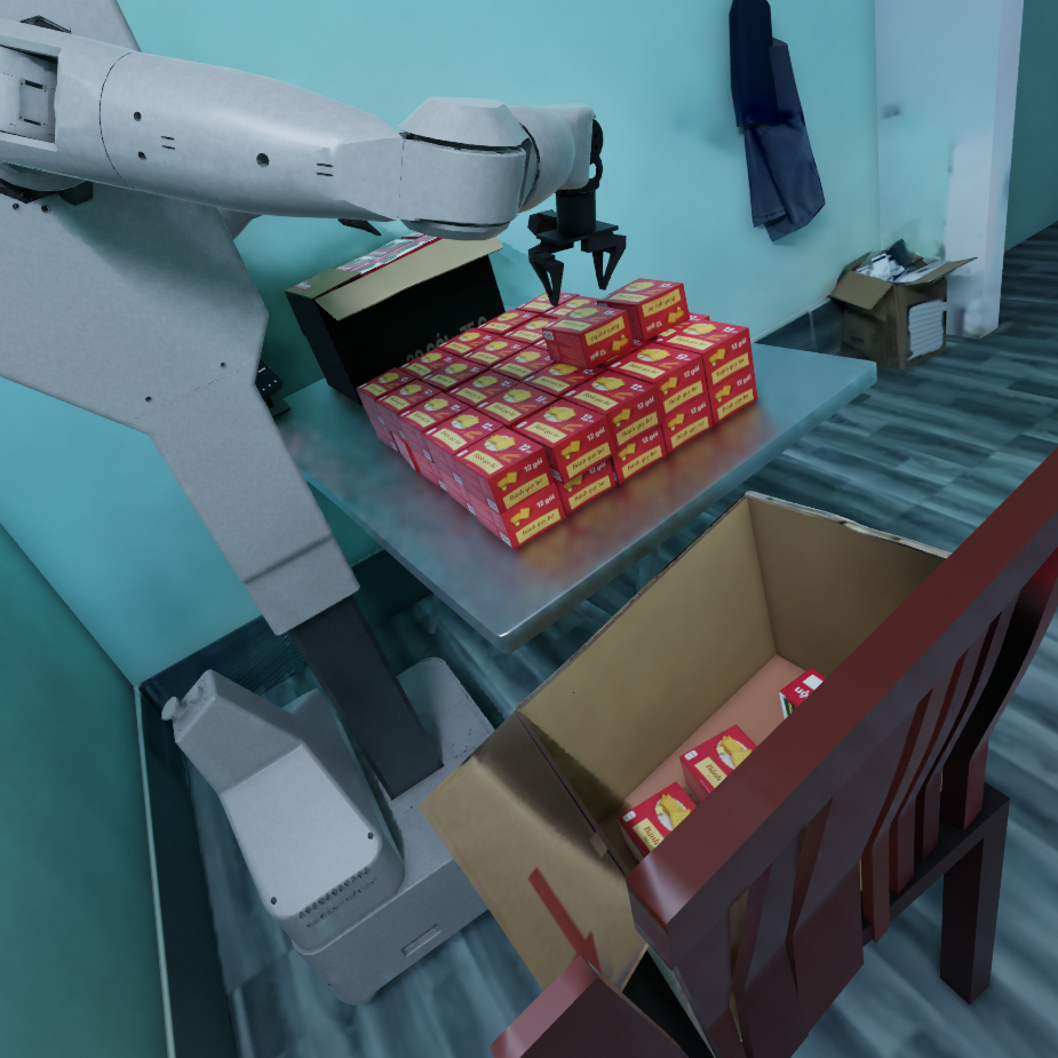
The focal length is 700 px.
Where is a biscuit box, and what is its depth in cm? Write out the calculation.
Position in the image: (577, 336)
Endpoints: (549, 356), (627, 315)
Size in pixels = √((627 - 549)² + (356 - 315)²) = 88 px
True size ≈ 14.6 cm
Depth = focal length × true size / size in pixels = 700 × 14.6 / 88 = 116.1 cm
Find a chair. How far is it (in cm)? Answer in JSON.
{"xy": [833, 781], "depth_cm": 38.7}
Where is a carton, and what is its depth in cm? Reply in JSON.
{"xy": [896, 339], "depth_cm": 247.2}
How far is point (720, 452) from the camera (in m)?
1.01
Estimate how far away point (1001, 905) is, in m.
1.15
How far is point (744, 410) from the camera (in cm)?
108.3
